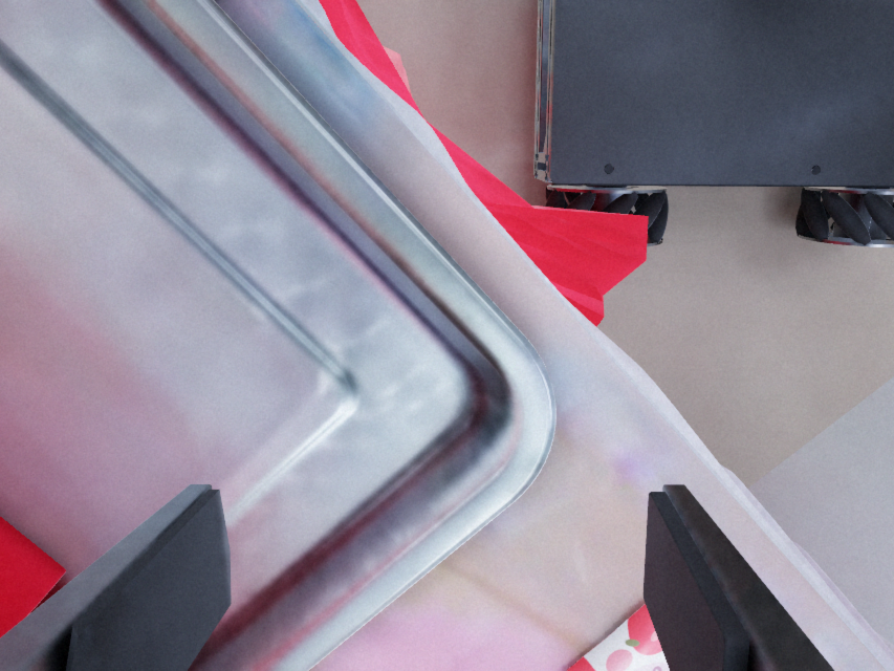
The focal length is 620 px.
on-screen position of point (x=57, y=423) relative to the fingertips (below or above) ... above
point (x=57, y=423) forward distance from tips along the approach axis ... 5.7cm
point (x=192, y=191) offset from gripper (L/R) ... 6.7cm to the left
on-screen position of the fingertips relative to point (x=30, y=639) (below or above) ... above
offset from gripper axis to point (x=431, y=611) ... 1.0cm to the left / 6.6cm down
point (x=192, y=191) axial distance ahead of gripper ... 5.6cm
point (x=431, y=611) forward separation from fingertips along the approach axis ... 7.1cm
